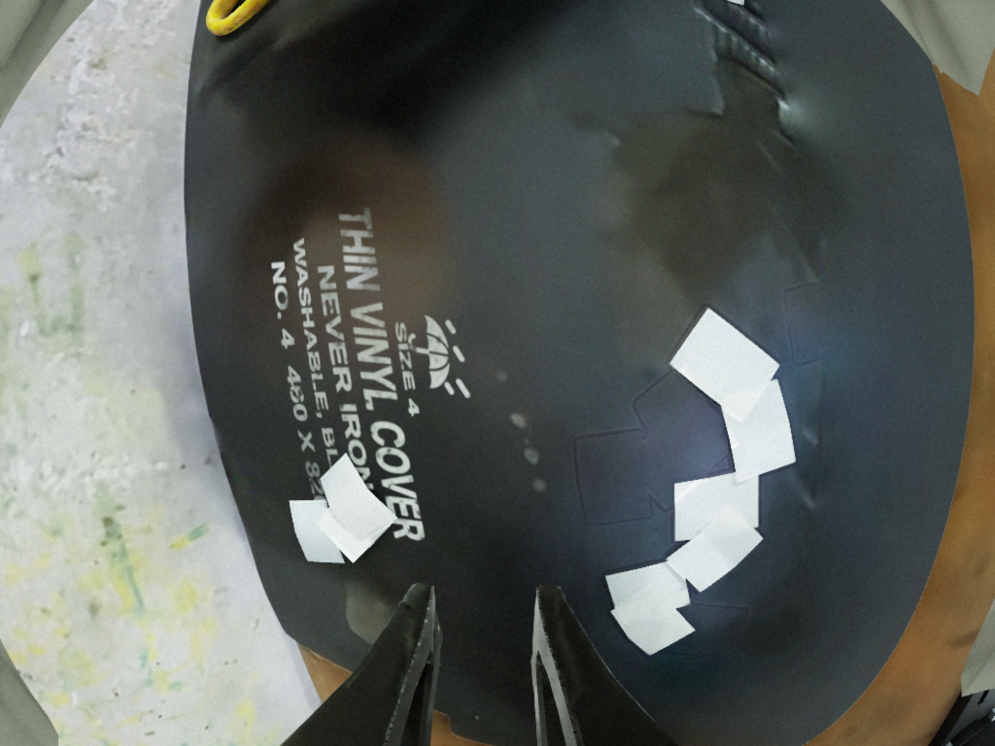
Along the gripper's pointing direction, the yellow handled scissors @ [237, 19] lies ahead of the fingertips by 0.14m.
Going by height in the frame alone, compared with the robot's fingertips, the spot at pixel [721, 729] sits lower.
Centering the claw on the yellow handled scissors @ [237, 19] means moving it 0.12m left and 0.18m up.
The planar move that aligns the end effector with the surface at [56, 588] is 0.19m left and 0.05m down.
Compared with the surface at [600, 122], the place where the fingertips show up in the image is lower.
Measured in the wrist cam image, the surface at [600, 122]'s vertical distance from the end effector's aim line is 0.10m up.
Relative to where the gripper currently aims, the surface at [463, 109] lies 0.01m left and 0.11m up.
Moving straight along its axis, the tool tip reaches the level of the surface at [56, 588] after 0.01m.
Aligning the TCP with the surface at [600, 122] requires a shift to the right.
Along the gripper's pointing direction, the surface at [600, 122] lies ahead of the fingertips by 0.09m.
